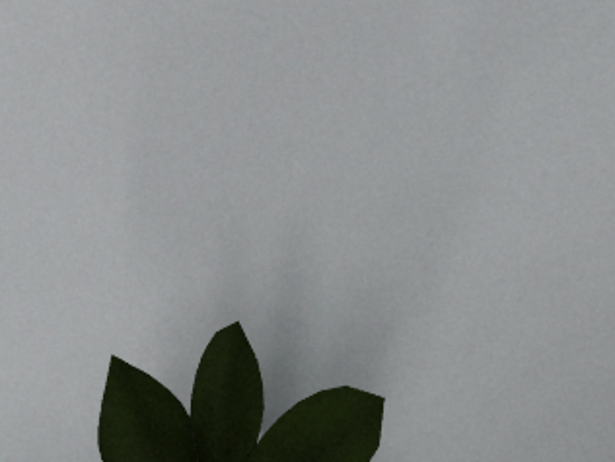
The spot at <366, 28> — depth (millimeters)?
186 mm.

What distance is the spot at <481, 55> from the camera at (millimeters)?
188 mm.

What's the camera's distance to the spot at <127, 34> (millimeters)?
183 mm.

What distance is the spot at <205, 174> from the camera at (millimeters)?
189 mm.

